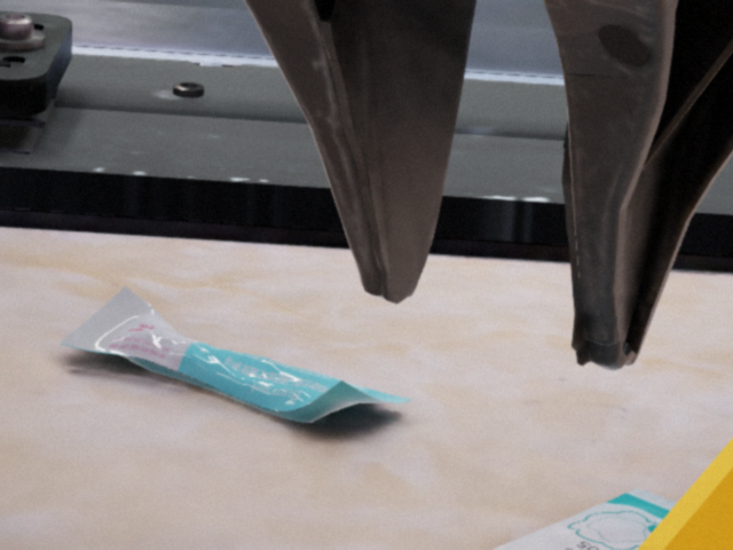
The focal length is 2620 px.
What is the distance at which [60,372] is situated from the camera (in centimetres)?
53.7

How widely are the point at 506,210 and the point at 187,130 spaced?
9.7 centimetres

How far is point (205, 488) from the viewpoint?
485 mm

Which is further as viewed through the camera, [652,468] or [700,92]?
[652,468]

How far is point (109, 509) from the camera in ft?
1.553

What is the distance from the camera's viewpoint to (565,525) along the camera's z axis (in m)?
0.470

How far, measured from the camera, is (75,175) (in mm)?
664

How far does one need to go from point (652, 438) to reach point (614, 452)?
1.2cm

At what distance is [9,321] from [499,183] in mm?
161

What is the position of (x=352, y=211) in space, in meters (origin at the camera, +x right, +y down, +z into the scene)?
(-0.002, -0.010, 0.431)

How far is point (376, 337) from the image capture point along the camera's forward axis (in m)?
0.569

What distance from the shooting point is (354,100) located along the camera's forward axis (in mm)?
413

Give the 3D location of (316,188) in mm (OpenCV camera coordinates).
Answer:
(-13, -22, 664)

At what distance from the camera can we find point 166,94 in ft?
2.411

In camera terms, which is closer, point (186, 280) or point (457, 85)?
point (457, 85)

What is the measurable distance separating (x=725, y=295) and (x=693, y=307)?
0.014 metres

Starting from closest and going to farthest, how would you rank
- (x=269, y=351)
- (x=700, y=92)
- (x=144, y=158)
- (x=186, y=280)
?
(x=700, y=92) → (x=269, y=351) → (x=186, y=280) → (x=144, y=158)

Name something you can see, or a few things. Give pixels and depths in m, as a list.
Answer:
- teal silver small packet (277,389): 0.523 m
